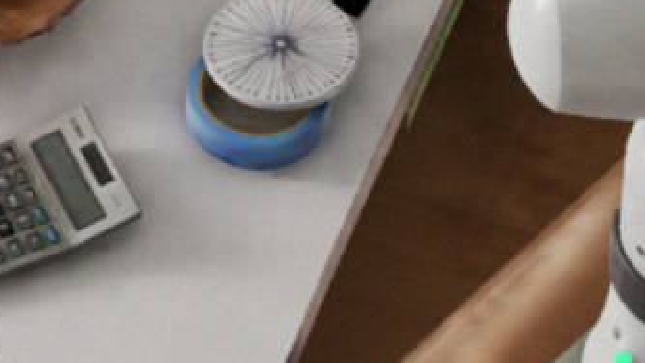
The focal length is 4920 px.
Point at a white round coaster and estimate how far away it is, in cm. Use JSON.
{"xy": [258, 64], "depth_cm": 322.8}
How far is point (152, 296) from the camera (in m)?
3.142
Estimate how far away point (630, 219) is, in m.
2.895
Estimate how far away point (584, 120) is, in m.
4.213
